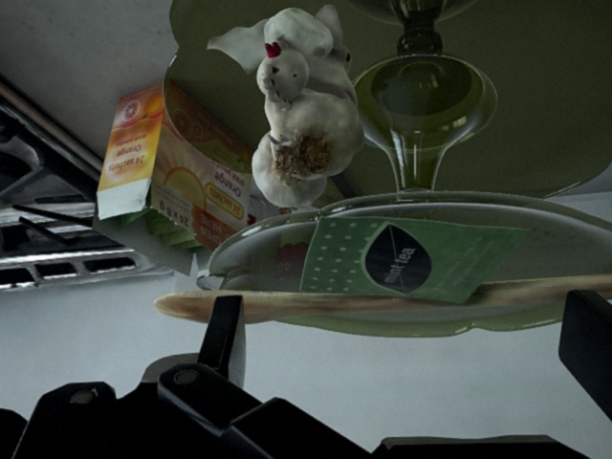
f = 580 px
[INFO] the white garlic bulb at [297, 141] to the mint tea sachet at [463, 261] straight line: 0.097 metres
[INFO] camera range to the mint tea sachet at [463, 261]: 0.248 metres
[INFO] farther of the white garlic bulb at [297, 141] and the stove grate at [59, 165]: the stove grate
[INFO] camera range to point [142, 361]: 0.806 metres
